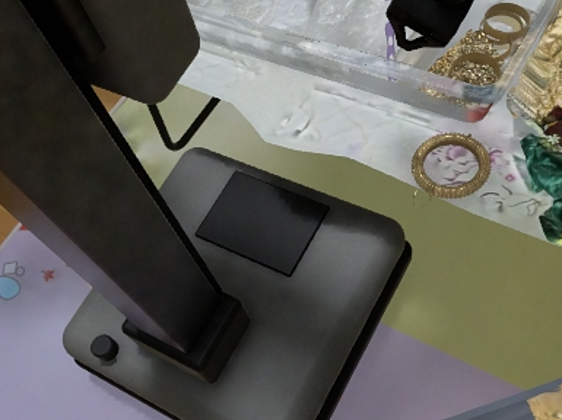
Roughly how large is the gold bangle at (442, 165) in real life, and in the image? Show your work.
Real span ≈ 10.1 cm
Edge pixels: (412, 165), (491, 165)
Apparent span = 491 − 412 = 79 px
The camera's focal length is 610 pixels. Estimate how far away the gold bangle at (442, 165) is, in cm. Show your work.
Depth = focal length × real span / apparent span = 610 × 10.1 / 79 = 78.0 cm
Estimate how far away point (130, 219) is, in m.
0.65
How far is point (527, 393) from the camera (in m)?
0.79
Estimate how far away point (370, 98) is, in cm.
88.4
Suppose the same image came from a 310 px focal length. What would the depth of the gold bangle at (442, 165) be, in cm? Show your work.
Depth = focal length × real span / apparent span = 310 × 10.1 / 79 = 39.6 cm
